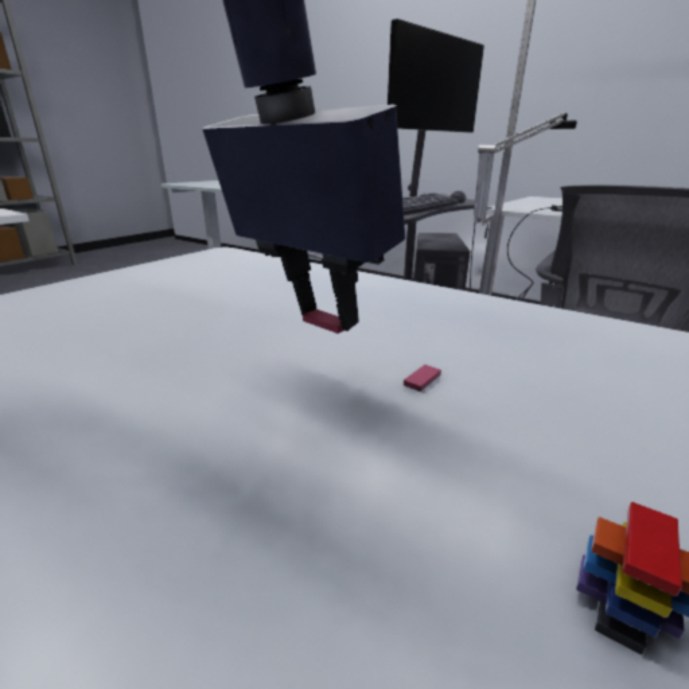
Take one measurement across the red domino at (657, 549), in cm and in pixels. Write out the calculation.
Physical size ≈ 2.4 cm
Endpoints: (624, 549), (679, 549)
Size in pixels = 679 − 624 = 55 px
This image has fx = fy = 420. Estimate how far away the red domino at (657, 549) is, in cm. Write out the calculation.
Depth = focal length × physical size / size in pixels = 420 × 2.4 / 55 = 18.3 cm
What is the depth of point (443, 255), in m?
1.715
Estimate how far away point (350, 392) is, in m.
0.397
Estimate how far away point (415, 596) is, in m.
0.216
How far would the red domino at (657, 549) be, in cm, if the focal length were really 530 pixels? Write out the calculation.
Depth = focal length × physical size / size in pixels = 530 × 2.4 / 55 = 23.1 cm
